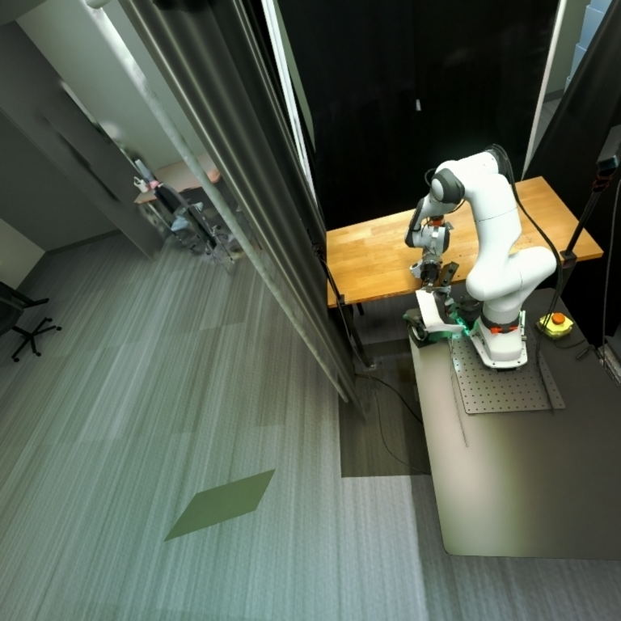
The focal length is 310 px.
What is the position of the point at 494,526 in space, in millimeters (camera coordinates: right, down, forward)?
(547, 643, 910)

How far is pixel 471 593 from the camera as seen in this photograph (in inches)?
56.26

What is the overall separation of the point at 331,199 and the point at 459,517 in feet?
5.898

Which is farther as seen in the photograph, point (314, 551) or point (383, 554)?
point (314, 551)

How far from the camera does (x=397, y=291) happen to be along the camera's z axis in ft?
4.925

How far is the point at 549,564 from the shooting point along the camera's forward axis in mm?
1402

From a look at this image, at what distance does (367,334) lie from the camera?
2.417 meters

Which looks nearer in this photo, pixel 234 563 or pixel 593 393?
pixel 593 393

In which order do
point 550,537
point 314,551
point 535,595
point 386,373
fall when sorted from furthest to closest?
point 386,373, point 314,551, point 535,595, point 550,537

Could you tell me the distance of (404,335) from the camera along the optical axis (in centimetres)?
230.9

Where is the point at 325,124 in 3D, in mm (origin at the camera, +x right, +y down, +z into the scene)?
(79, -980, 1615)

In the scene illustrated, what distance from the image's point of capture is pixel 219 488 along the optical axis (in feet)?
6.829

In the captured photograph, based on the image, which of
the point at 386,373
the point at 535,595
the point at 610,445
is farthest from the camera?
the point at 386,373

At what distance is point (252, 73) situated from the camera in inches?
45.42

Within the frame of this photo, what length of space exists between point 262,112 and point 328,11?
564 mm

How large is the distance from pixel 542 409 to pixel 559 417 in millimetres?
53

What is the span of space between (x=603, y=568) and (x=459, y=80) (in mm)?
2351

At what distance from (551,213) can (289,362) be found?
1.907 m

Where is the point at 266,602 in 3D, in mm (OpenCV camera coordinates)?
(-238, 1575, 1649)

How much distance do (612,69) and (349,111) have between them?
1.066 m

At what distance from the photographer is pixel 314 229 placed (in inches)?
67.19

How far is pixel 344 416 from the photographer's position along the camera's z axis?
209.7 centimetres

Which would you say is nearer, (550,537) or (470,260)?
(550,537)
